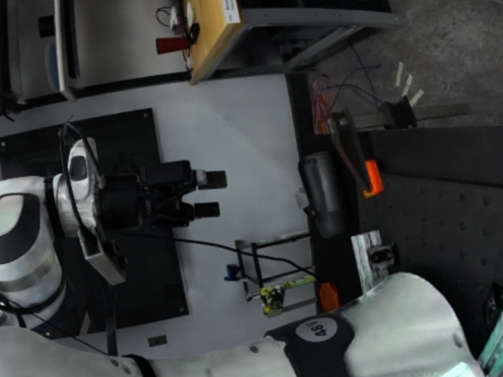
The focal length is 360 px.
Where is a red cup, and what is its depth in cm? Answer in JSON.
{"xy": [161, 48], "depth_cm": 168.3}
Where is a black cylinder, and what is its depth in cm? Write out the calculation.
Position in the image: (324, 210)
Opposite edges: (309, 155), (332, 235)
Apparent size = √((332 - 309)² + (235 - 155)²) = 83 px
Physical size ≈ 11.2 cm
Depth = focal length × physical size / apparent size = 360 × 11.2 / 83 = 48.6 cm
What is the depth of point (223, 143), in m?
2.079
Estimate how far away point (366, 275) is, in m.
0.376
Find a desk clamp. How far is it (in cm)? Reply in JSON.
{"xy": [343, 131], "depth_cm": 37.7}
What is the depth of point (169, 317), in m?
2.042
